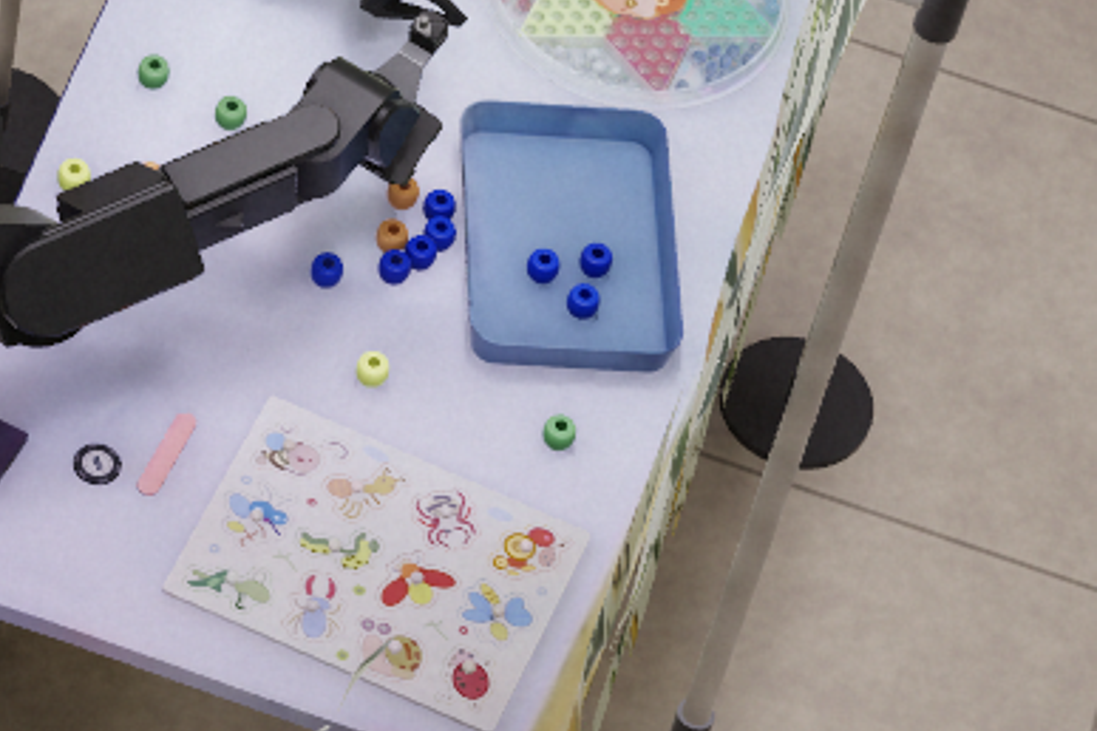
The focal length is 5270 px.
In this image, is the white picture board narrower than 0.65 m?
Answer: Yes.
